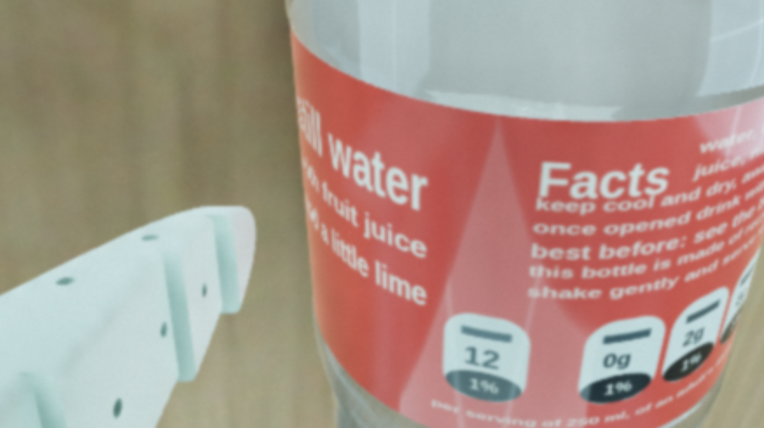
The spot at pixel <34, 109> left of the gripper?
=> Yes.
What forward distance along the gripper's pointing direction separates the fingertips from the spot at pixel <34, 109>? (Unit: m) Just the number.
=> 0.030
